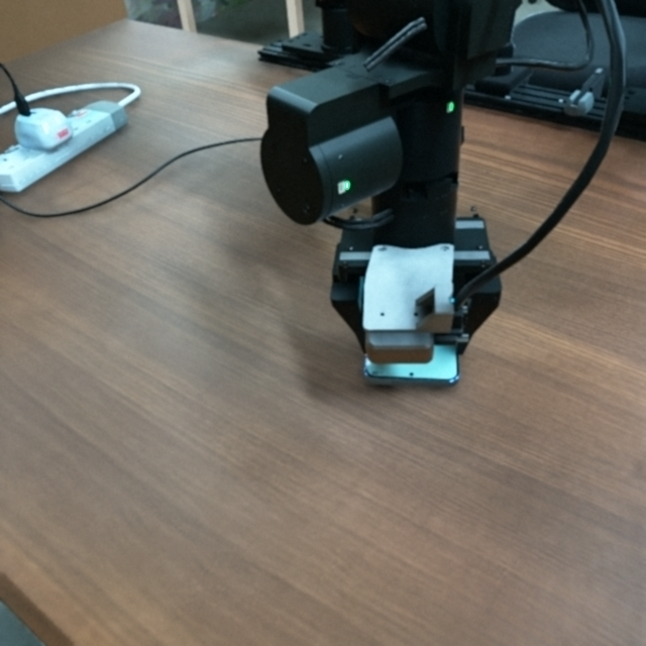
Prompt: Of the two, pixel (409, 641) and the white charger plug at (55, 124), which is closest to the camera?
Response: pixel (409, 641)

Prompt: Distance of pixel (232, 208) from the lens? Give it in millimeters.
Response: 701 mm

Prompt: distance camera the white power strip at (96, 119)
Give it in millimeters.
Response: 843 mm

Prompt: Estimate the distance between the camera and pixel (576, 366). Give it in millimeters.
Response: 490 mm

Prompt: Camera-to-pixel (478, 480) range? Give it in millimeters.
Response: 421 mm

Prompt: At what distance from the camera does pixel (262, 583) appear? Give it in millimeters.
Response: 379 mm

